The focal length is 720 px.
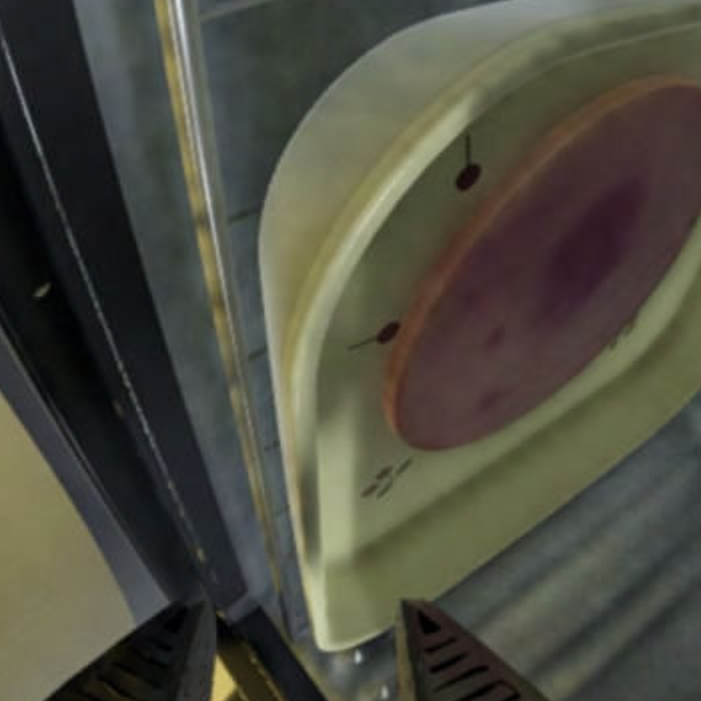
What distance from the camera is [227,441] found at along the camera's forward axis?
148 millimetres

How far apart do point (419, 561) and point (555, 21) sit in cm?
14.7

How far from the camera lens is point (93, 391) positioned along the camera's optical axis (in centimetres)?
12.1

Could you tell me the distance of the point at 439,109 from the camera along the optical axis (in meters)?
0.054

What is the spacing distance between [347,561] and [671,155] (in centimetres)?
11.7

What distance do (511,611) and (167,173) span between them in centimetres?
18.6

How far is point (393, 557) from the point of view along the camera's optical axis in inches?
6.92

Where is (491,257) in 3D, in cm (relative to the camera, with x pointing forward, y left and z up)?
(10.4, -2.1, 1.4)

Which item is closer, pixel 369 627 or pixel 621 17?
pixel 621 17

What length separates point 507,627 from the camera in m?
0.218

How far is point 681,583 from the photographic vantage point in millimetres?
226

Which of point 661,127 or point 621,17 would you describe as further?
point 661,127

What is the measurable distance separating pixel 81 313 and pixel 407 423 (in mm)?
60

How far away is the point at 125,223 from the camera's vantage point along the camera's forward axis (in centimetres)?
9.3

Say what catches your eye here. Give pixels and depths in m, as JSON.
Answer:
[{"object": "white square food dish", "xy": [375, 135], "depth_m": 0.058}, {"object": "pink round ham slice", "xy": [481, 375], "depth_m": 0.133}]

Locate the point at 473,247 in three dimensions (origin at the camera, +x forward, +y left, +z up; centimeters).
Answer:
(9.9, -1.7, 1.5)

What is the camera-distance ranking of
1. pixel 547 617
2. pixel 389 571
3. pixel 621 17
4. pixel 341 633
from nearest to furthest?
pixel 621 17
pixel 341 633
pixel 389 571
pixel 547 617

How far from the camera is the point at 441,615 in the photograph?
0.295 ft
